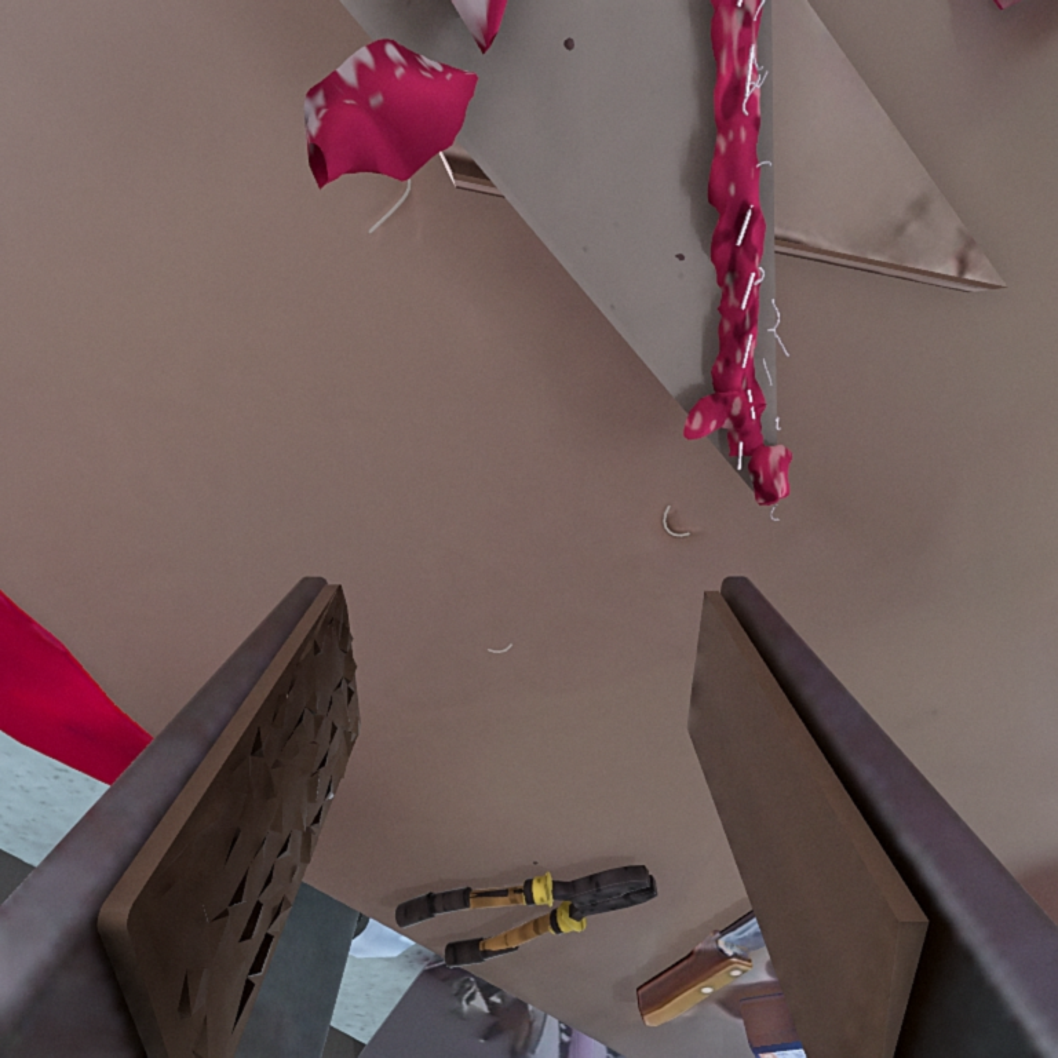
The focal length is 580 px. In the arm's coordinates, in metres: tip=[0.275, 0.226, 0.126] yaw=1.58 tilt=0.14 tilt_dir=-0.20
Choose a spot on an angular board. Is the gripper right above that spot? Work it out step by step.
Angular board: at (595, 98)
Where the gripper would land: (539, 385)
Error right in the image: about 0.014 m
Error up in the image: about 0.080 m
Image right, in the arm's axes = (cos(yaw), sin(yaw)) = (cos(1.58), sin(1.58)) = (-0.009, 1.000)
Image up, in the arm's axes = (-sin(yaw), cos(yaw)) = (-1.000, -0.009)
Move = error right * image right + error up * image up = 0.014 * (-0.009, 1.000) + 0.080 * (-1.000, -0.009) = (-0.080, 0.013) m
New position = tip + move = (0.275, 0.226) + (-0.080, 0.013) = (0.195, 0.239) m
Length of the move = sqrt((-0.080)^2 + 0.013^2) = 0.081 m
Lined up (within 0.02 m)? 0.081 >= 0.02, so no
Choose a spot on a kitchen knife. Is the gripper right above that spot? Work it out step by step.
Kitchen knife: at (743, 938)
Where the gripper would land: (539, 385)
Error right in the image: about 0.140 m
Error up in the image: about -0.366 m
Image right, in the arm's axes = (cos(yaw), sin(yaw)) = (cos(1.58), sin(1.58)) = (-0.009, 1.000)
Image up, in the arm's axes = (-sin(yaw), cos(yaw)) = (-1.000, -0.009)
Move = error right * image right + error up * image up = 0.140 * (-0.009, 1.000) + (-0.366) * (-1.000, -0.009) = (0.365, 0.143) m
New position = tip + move = (0.275, 0.226) + (0.365, 0.143) = (0.640, 0.369) m
Length of the move = sqrt(0.365^2 + 0.143^2) = 0.392 m
Lined up (within 0.02 m)? 0.392 >= 0.02, so no
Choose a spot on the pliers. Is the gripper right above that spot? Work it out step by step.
Pliers: at (533, 890)
Where the gripper would land: (539, 385)
Error right in the image: about 0.000 m
Error up in the image: about -0.308 m
Image right, in the arm's axes = (cos(yaw), sin(yaw)) = (cos(1.58), sin(1.58)) = (-0.009, 1.000)
Image up, in the arm's axes = (-sin(yaw), cos(yaw)) = (-1.000, -0.009)
Move = error right * image right + error up * image up = 0.000 * (-0.009, 1.000) + (-0.308) * (-1.000, -0.009) = (0.308, 0.003) m
New position = tip + move = (0.275, 0.226) + (0.308, 0.003) = (0.583, 0.229) m
Length of the move = sqrt(0.308^2 + 0.003^2) = 0.308 m
Lined up (within 0.02 m)? 0.308 >= 0.02, so no
